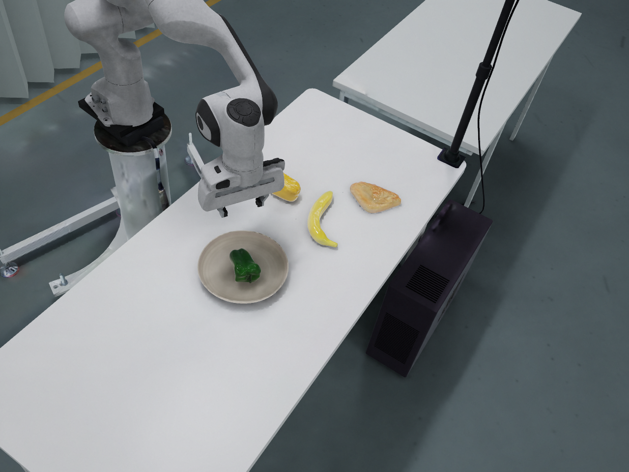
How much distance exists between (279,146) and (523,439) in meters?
1.363

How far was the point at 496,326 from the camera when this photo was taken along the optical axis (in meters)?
2.434

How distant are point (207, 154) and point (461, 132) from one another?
150.9 cm

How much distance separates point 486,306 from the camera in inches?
98.30

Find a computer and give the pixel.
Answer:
(461, 231)

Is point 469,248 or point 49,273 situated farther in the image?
point 49,273

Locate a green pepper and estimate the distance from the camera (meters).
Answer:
[240, 266], 1.419 meters

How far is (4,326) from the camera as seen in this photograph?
7.234 feet

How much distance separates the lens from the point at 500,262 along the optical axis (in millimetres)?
2661

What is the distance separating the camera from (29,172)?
106.97 inches

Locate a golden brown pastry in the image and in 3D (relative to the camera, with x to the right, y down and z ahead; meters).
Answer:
(387,199), at (0.209, -0.103, 1.679)

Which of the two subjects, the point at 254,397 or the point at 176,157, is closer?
the point at 254,397

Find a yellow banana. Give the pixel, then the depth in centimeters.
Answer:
(319, 211), 161.4 centimeters

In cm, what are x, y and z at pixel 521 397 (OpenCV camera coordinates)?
(78.3, 61.2, 223.7)

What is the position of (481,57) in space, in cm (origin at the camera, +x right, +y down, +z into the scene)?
(66.5, -71.0, 235.1)

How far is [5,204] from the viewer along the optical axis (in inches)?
101.55

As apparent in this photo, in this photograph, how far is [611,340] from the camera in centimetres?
245.0

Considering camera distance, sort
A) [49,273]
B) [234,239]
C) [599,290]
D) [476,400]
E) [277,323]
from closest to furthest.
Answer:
[277,323] → [234,239] → [476,400] → [49,273] → [599,290]

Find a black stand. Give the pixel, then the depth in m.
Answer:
[457, 158], 1.847 m

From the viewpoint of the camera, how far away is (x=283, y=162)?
4.401 feet

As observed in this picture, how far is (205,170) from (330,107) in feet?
2.651

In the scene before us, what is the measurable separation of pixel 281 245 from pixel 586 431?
143.2 cm
